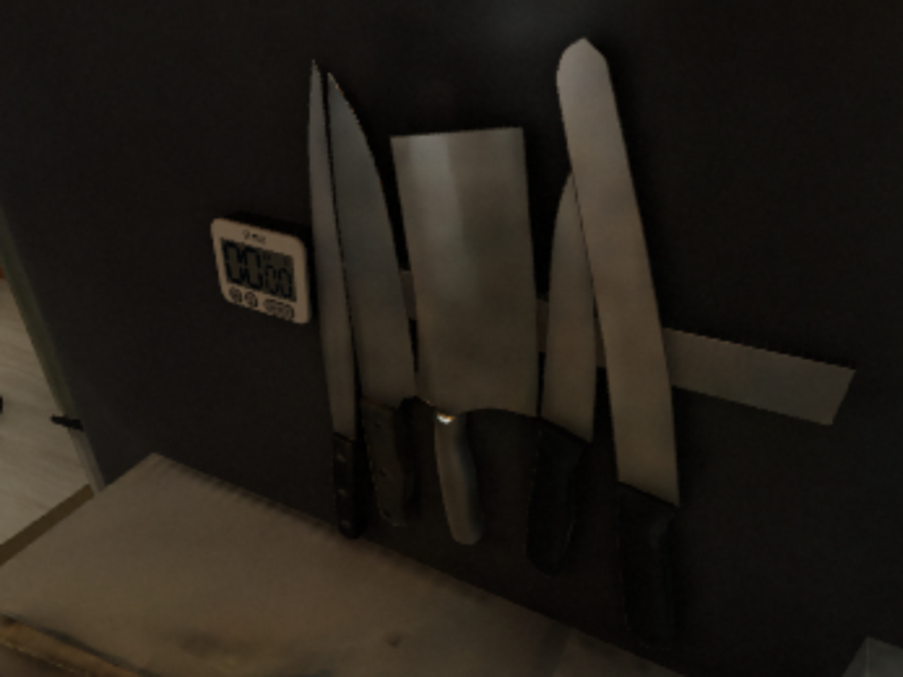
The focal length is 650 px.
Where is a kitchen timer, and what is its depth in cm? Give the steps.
Position in the image: (261, 269)
Edge pixels: (260, 216), (268, 314)
Size in pixels = √((268 - 260)² + (314 - 216)²) = 98 px
Actual size ≈ 6.6 cm
Depth = focal length × actual size / size in pixels = 650 × 6.6 / 98 = 43.8 cm
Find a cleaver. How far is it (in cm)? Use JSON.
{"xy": [459, 318], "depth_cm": 39.4}
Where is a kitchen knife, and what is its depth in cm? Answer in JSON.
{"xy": [576, 300], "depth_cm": 35.2}
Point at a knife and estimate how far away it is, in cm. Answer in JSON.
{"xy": [633, 371], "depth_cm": 35.4}
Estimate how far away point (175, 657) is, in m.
0.497
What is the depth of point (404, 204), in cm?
37.2
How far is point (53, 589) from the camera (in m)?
0.552
